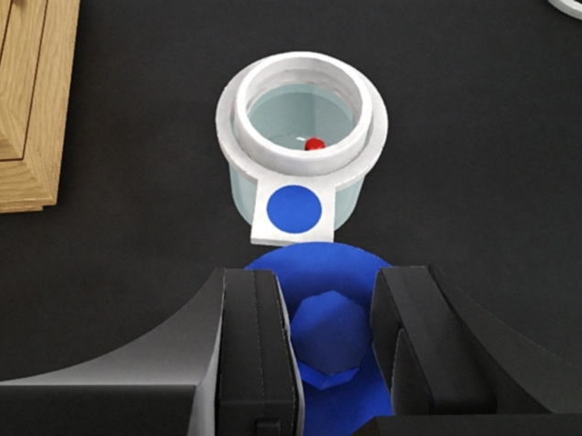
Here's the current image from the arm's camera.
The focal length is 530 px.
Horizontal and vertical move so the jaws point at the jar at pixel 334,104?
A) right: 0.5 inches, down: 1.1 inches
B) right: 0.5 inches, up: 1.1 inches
B)
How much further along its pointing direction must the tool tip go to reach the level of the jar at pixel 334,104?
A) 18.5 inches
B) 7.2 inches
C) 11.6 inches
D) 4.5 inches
D)
